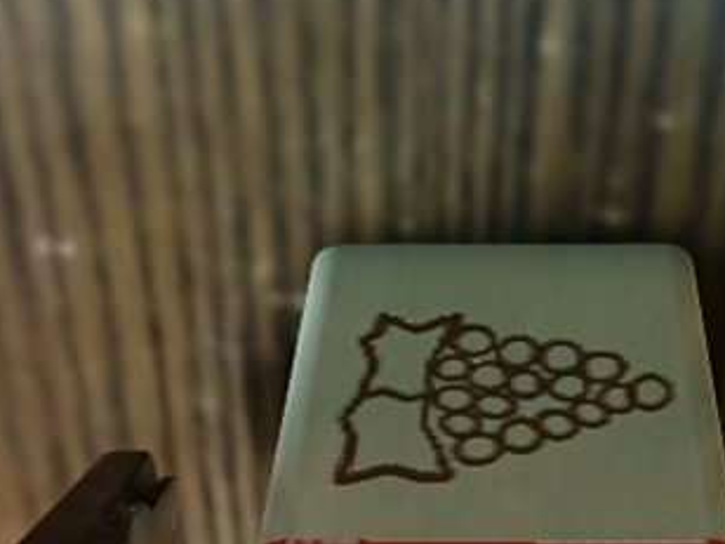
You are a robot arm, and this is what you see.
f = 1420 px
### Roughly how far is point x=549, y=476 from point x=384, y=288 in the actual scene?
~2.2 cm.

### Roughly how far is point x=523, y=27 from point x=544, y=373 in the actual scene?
~2.4 cm.

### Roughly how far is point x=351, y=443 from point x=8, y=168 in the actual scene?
~3.6 cm.

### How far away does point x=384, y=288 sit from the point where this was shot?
~10.7 cm.

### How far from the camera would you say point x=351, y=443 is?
~9.4 cm.

